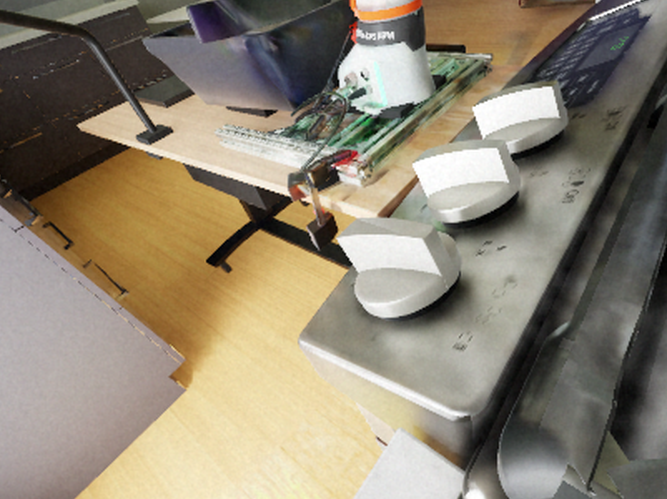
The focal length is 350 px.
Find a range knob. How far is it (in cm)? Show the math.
Pixel: (511, 113)
Opposite edges: (512, 86), (535, 154)
Size in the image = √((535 − 512)² + (154 − 86)²) = 72 px
Actual size ≈ 4.6 cm
Distance = focal length × actual size / size in the image = 350 × 4.6 / 72 = 22.4 cm
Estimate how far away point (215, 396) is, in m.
1.19
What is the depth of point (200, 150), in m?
0.81
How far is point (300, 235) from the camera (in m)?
1.55
